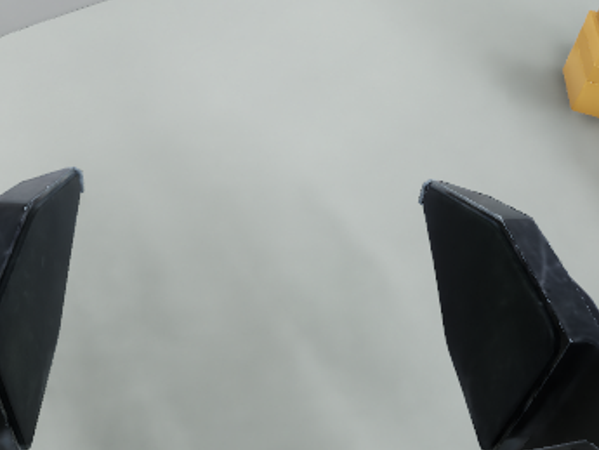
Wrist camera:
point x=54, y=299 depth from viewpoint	8.6 centimetres
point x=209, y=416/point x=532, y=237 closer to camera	Point x=532, y=237
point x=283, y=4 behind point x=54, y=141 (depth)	6.5 centimetres
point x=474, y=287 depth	9.1 centimetres
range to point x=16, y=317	6.6 centimetres
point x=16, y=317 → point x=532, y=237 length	7.2 centimetres
